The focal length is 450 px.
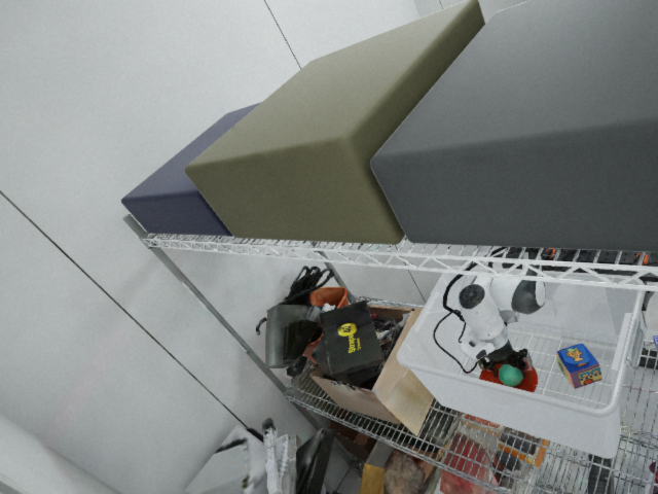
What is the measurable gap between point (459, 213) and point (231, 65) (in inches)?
52.19

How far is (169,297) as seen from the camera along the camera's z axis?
150.1cm

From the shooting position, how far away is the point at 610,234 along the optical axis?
45.3cm

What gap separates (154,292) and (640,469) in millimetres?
1828

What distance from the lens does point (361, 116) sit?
0.602 m

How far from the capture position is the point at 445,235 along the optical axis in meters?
0.593

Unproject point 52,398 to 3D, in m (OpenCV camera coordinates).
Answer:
(-0.796, 0.437, 1.283)

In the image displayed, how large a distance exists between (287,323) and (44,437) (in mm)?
781

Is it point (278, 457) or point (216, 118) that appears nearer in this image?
point (278, 457)

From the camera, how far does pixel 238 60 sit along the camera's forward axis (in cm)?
162.4

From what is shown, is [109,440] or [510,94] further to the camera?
[109,440]

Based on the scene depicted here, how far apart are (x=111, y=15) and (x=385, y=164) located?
1201 millimetres

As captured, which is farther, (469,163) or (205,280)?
(205,280)

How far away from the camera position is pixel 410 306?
171.5 centimetres

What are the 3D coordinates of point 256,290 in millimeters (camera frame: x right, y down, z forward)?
(-283, 171, 1740)

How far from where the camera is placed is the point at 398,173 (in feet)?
1.842

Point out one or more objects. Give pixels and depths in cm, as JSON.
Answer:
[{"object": "black box", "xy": [357, 347], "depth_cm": 137.0}, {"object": "cube", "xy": [579, 364], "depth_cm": 117.2}]

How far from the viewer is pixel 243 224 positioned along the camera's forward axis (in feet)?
2.964
